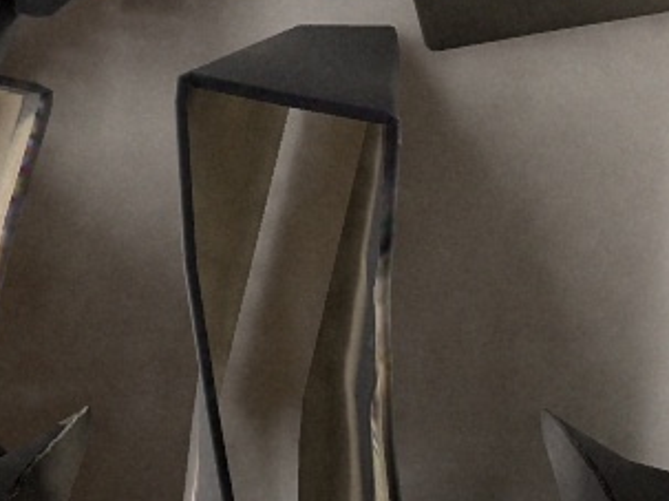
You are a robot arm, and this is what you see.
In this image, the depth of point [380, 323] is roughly 168 millimeters.
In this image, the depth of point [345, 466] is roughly 208 millimeters.
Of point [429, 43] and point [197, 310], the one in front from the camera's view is point [197, 310].
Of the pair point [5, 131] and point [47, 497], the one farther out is point [5, 131].
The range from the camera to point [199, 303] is 169 millimeters.
